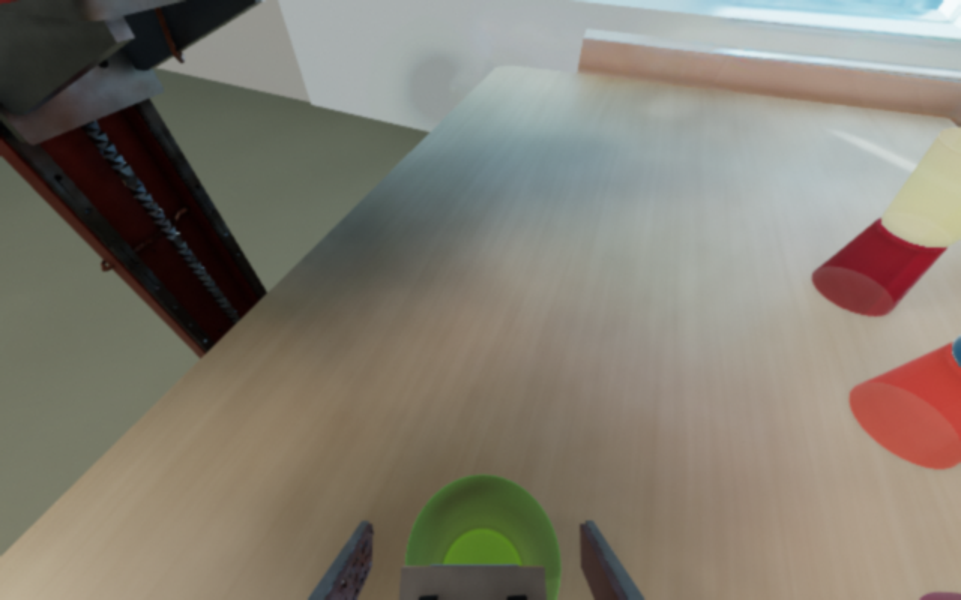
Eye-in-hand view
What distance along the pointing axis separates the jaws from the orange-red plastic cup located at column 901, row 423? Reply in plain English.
About 118mm.
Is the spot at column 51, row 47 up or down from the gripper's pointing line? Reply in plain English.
It's up.
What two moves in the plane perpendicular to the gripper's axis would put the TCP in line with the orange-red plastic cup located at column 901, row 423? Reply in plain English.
It's 326mm right and 25mm up.
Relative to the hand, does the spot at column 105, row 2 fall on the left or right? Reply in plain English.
That's left.
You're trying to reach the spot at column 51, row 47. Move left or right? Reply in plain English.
Hmm, left.
